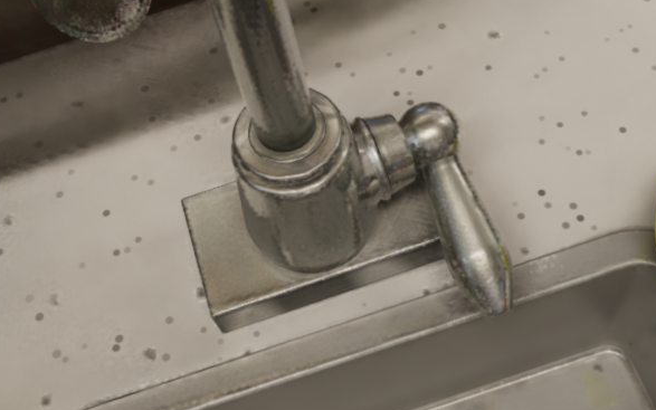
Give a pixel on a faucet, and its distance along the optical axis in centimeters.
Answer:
(271, 77), 21.1 centimeters

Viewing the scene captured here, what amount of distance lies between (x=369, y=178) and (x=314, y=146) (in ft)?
0.09

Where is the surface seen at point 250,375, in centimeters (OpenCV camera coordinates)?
(-2.7, 6.0, 29.0)

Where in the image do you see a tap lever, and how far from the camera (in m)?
[482,256], 0.263 m

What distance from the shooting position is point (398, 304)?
297 millimetres

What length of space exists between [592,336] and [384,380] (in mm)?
91

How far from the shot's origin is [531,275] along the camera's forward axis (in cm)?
29.5

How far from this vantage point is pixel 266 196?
24.7 centimetres

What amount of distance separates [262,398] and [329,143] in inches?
4.07

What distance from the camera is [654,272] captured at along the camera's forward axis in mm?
293

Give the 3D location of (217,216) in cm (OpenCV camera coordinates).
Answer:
(-4.1, 0.4, 30.3)

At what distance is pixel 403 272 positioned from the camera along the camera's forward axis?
0.991 feet

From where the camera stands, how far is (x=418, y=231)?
0.29 m

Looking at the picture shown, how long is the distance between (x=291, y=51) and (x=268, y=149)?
4.2 cm

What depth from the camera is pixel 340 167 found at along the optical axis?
0.810 ft

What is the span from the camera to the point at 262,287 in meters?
0.29

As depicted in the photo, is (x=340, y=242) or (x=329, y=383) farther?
(x=329, y=383)

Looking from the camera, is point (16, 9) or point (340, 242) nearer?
point (340, 242)

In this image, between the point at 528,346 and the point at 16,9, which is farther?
the point at 16,9
